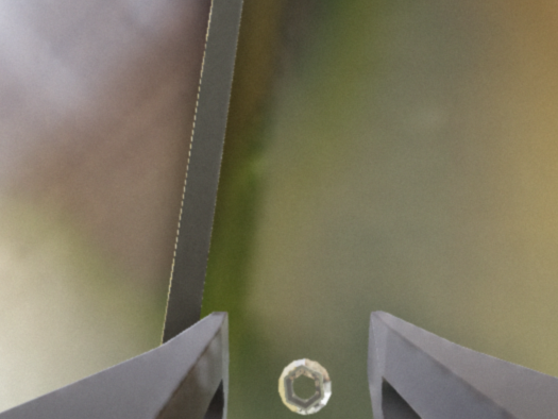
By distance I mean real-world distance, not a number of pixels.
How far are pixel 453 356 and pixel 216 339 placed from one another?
3.7cm

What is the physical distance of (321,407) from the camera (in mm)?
131

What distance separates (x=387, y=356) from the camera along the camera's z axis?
10.6 cm

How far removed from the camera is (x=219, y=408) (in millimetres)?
110

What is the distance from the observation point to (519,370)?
0.08m

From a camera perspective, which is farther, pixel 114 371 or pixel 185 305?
pixel 185 305

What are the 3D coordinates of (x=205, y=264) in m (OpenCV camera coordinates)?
(-0.014, 0.010, 0.117)

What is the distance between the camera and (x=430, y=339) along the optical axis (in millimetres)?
94

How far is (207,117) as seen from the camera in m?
0.12

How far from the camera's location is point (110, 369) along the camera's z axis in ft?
0.25

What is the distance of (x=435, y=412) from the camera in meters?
0.08

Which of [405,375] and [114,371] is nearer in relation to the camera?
[114,371]

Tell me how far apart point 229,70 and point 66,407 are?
8.0 cm

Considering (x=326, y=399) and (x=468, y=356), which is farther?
(x=326, y=399)

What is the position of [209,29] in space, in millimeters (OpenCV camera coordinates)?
(-14, -38, 126)

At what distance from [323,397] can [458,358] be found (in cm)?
5.2
